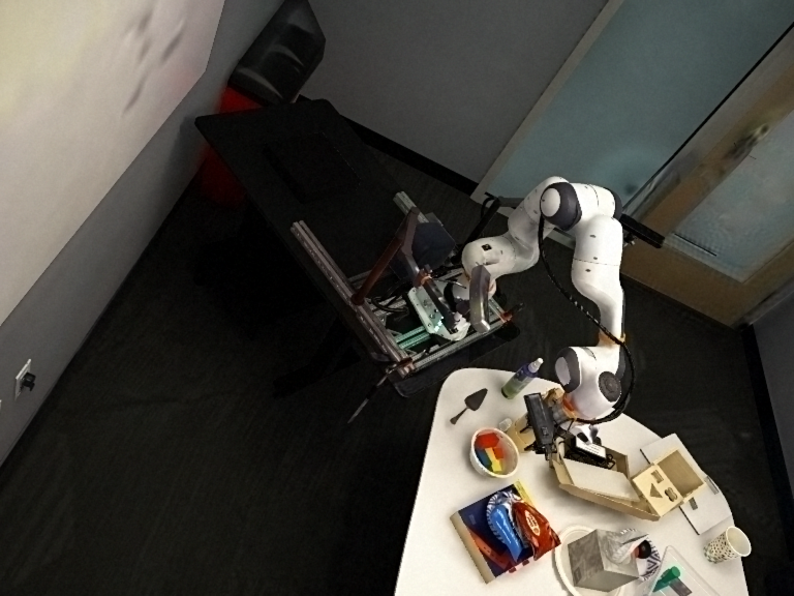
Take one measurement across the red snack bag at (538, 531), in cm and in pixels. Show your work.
True span ~ 13.2 cm
Opposite edges: (527, 503), (547, 551)
Span in the image = sqrt((547 - 527)**2 + (551 - 503)**2) = 52 px
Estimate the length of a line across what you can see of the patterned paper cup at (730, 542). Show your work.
True span ~ 13.1 cm
Opposite edges: (703, 550), (747, 538)
Span in the image = sqrt((747 - 703)**2 + (550 - 538)**2) = 46 px
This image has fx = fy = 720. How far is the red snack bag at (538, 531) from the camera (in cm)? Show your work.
Distance = focal length * true span / span in the image = 720 * 13.2 / 52 = 182.8 cm
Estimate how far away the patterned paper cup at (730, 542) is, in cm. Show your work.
Distance = focal length * true span / span in the image = 720 * 13.1 / 46 = 205.0 cm
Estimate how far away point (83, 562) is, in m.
2.18
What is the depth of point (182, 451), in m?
2.53
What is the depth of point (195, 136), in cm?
284.9
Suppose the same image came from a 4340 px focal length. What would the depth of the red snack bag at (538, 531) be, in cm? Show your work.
Distance = focal length * true span / span in the image = 4340 * 13.2 / 52 = 1101.7 cm
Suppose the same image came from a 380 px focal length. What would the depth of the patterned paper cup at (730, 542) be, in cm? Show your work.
Distance = focal length * true span / span in the image = 380 * 13.1 / 46 = 108.2 cm
